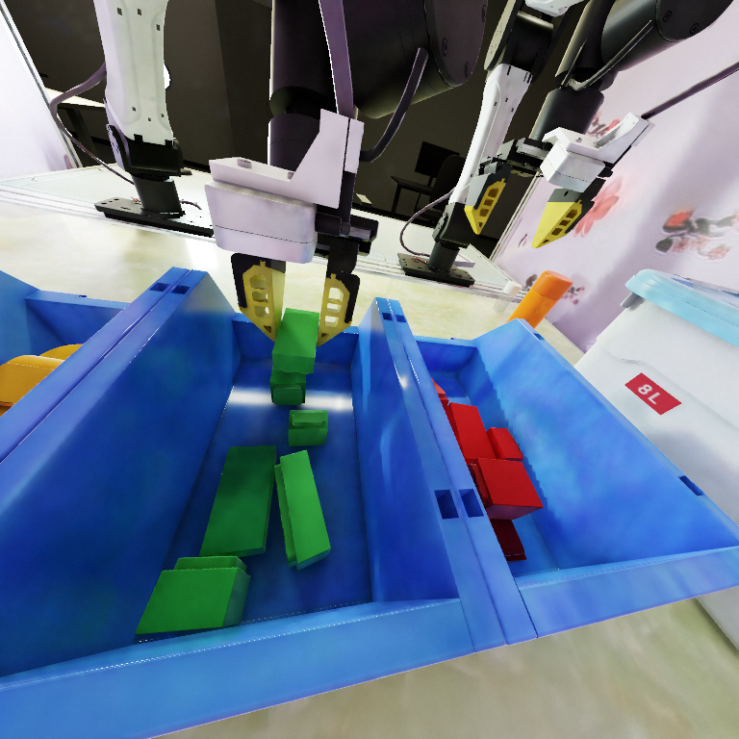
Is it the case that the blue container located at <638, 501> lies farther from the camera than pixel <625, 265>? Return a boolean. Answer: false
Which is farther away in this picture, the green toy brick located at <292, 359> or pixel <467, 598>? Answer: green toy brick located at <292, 359>
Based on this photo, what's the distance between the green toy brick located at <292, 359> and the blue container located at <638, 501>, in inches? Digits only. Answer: 9.7
